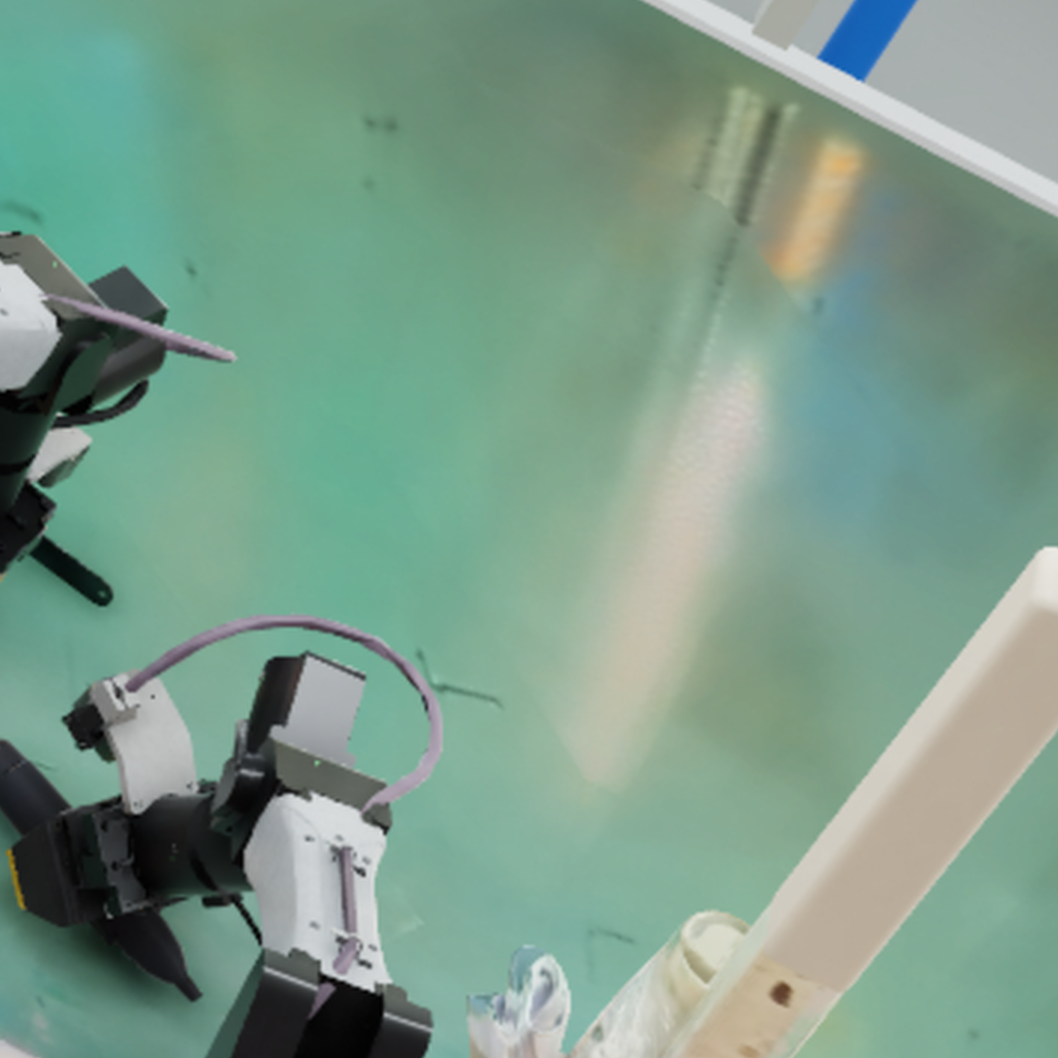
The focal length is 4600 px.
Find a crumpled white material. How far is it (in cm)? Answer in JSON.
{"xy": [524, 1044], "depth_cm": 244.2}
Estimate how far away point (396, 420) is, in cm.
304.6
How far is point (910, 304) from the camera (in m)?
3.362
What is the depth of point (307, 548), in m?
2.927
